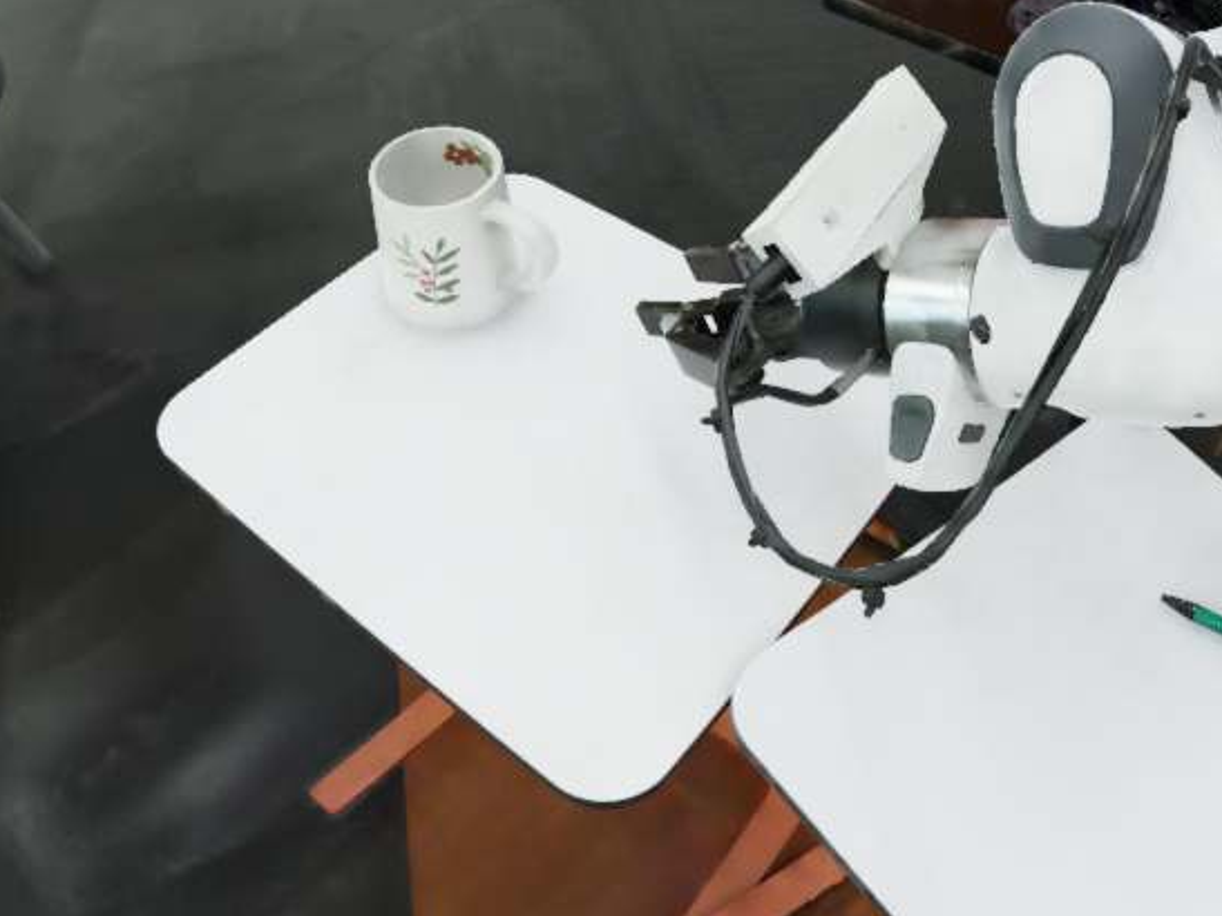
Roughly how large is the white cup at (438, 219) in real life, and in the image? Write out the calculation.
Physical size ≈ 13.8 cm
Endpoints: (389, 143), (500, 314)
Size in pixels = √((500 - 389)² + (314 - 143)²) = 204 px
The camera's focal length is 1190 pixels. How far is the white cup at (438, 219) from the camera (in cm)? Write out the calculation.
Distance = focal length · physical size / size in pixels = 1190 · 13.8 / 204 = 80.5 cm
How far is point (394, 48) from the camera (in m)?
2.19
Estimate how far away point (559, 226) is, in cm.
86.2
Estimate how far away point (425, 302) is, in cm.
79.1
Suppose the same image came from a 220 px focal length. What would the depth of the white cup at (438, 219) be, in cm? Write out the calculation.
Distance = focal length · physical size / size in pixels = 220 · 13.8 / 204 = 14.9 cm
